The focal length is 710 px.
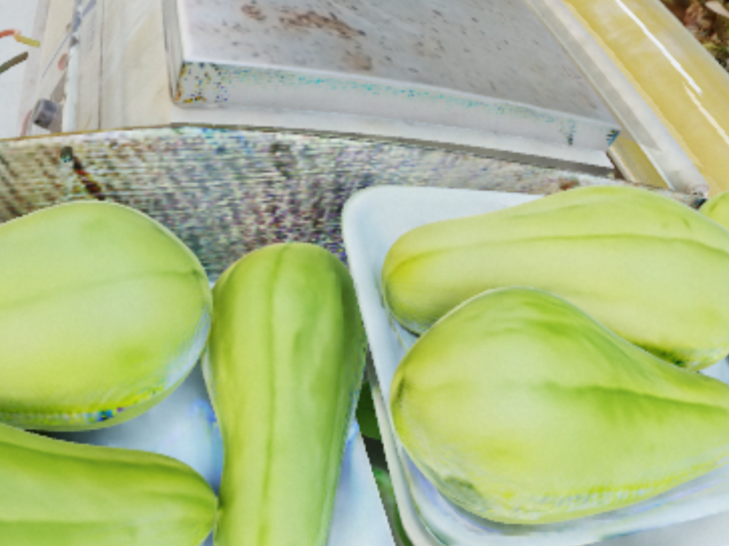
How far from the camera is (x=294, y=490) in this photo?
0.200 meters

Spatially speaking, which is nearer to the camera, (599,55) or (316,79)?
(316,79)

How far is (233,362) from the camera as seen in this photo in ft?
0.717

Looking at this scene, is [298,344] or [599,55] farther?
[599,55]

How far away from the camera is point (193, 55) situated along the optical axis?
0.221 metres

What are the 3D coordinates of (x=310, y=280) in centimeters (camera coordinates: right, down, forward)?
(-1.8, 0.2, 23.4)

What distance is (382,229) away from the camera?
252 mm

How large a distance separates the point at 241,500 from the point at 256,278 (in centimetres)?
7.2

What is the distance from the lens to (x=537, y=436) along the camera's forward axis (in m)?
0.159

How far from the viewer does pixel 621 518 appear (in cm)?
18.8

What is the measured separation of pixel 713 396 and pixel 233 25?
205mm

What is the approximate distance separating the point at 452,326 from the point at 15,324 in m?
0.118

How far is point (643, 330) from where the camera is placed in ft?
0.700

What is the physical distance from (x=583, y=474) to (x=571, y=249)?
0.077 meters

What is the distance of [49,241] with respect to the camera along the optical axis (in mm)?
189

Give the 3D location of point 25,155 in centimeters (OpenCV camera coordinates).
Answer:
(-10.7, -3.9, 20.7)

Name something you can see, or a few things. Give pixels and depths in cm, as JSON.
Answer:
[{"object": "chayote", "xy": [274, 420], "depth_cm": 21.0}]
